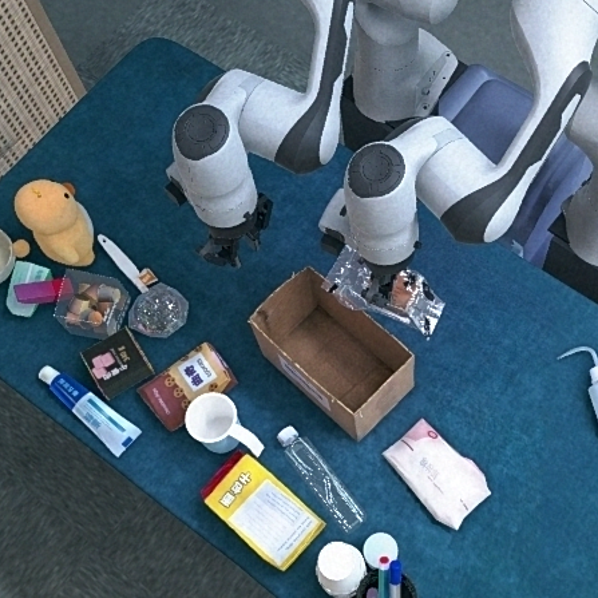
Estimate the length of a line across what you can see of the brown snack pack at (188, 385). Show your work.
Real span ≈ 14.0 cm
Edges: (153, 411), (223, 361)
Span in the image = √((223 − 153)² + (411 − 361)²) = 86 px
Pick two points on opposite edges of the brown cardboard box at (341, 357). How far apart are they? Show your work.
Real span ≈ 27.5 cm
Edges: (271, 293), (394, 406)
Span in the image = √((394 − 271)² + (406 − 293)²) = 167 px
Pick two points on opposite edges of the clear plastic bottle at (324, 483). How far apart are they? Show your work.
Real span ≈ 17.7 cm
Edges: (290, 439), (357, 526)
Span in the image = √((357 − 290)² + (526 − 439)²) = 110 px
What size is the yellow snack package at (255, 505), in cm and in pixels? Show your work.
Real span ≈ 18.4 cm
Edges: (218, 471), (303, 549)
Span in the image = √((303 − 218)² + (549 − 471)²) = 115 px
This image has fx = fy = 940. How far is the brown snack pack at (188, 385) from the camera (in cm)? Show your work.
Depth = focal length × real span ÷ span in the image = 940 × 14.0 ÷ 86 = 153.0 cm
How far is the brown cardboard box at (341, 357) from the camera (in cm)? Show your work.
Depth = focal length × real span ÷ span in the image = 940 × 27.5 ÷ 167 = 154.8 cm
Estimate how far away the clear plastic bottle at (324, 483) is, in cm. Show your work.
Depth = focal length × real span ÷ span in the image = 940 × 17.7 ÷ 110 = 151.3 cm
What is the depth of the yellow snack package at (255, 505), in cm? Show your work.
Depth = focal length × real span ÷ span in the image = 940 × 18.4 ÷ 115 = 150.4 cm
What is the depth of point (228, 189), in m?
1.20
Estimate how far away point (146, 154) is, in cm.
179.1
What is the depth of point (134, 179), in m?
1.77
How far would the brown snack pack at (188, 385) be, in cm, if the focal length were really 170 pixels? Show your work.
Depth = focal length × real span ÷ span in the image = 170 × 14.0 ÷ 86 = 27.7 cm
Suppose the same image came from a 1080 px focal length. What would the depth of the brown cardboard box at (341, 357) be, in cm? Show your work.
Depth = focal length × real span ÷ span in the image = 1080 × 27.5 ÷ 167 = 177.8 cm
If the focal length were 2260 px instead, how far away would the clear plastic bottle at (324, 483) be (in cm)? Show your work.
Depth = focal length × real span ÷ span in the image = 2260 × 17.7 ÷ 110 = 363.7 cm
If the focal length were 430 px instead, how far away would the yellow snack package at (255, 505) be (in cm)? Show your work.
Depth = focal length × real span ÷ span in the image = 430 × 18.4 ÷ 115 = 68.8 cm
